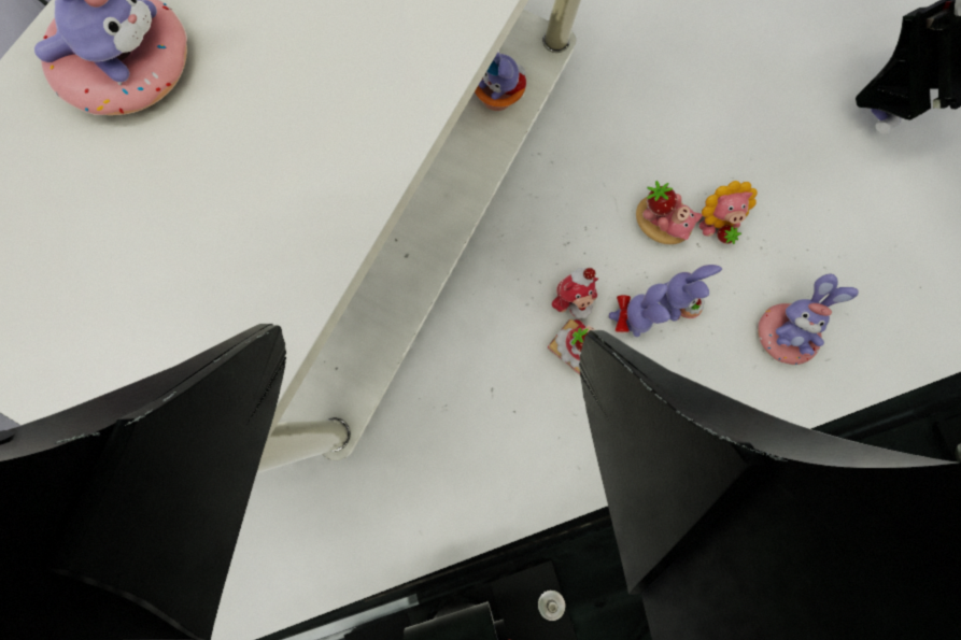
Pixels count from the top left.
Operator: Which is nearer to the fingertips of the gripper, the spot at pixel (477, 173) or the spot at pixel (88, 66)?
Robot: the spot at pixel (88, 66)
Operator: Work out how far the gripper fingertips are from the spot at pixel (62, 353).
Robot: 17.7 cm
